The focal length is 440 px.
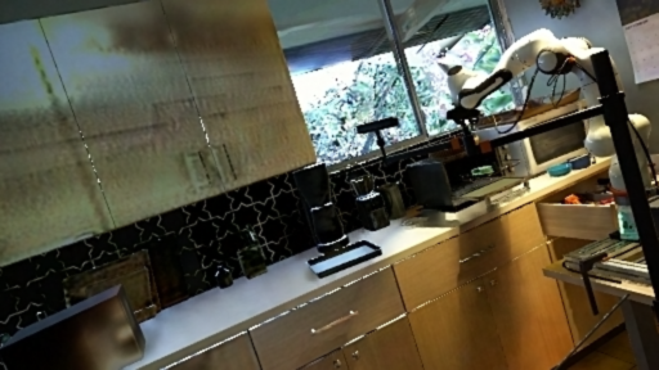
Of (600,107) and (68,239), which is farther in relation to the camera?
(68,239)

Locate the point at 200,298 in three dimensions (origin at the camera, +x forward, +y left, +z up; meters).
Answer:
(1.994, 0.592, -0.521)

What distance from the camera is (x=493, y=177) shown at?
2.237 metres

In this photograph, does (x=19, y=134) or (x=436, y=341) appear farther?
(x=436, y=341)

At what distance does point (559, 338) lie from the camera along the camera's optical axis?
80.32 inches

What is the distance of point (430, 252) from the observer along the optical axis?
5.883 ft

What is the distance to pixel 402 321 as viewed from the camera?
174.2 centimetres

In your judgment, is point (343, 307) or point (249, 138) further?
point (249, 138)

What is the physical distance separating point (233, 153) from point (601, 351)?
207.5cm

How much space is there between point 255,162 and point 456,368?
121.4 cm

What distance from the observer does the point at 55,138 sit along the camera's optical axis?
1.598 m

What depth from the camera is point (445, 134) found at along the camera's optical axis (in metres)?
2.605

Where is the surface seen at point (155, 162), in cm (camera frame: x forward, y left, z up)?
(171.8, 68.8, 8.9)

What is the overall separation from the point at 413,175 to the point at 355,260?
29.32 inches

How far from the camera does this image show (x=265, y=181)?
2.206 metres

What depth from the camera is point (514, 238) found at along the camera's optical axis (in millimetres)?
1957

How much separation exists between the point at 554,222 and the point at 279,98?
1.359 metres
